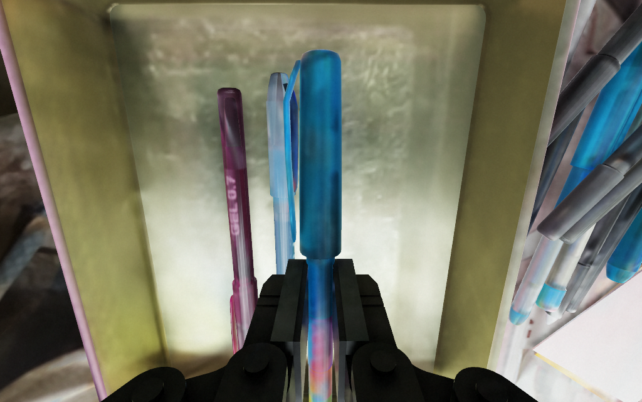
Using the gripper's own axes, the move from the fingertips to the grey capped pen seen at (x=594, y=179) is 0.118 metres to the right, 0.026 metres up and 0.044 metres forward.
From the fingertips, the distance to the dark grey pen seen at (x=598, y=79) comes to 0.135 metres.
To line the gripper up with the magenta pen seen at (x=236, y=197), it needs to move 0.038 metres to the left.
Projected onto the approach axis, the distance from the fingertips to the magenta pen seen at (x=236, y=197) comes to 0.047 metres.
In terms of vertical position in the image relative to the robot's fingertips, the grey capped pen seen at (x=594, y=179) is further up.
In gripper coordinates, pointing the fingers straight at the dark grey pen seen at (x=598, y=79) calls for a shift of 0.108 metres to the right and 0.066 metres up.
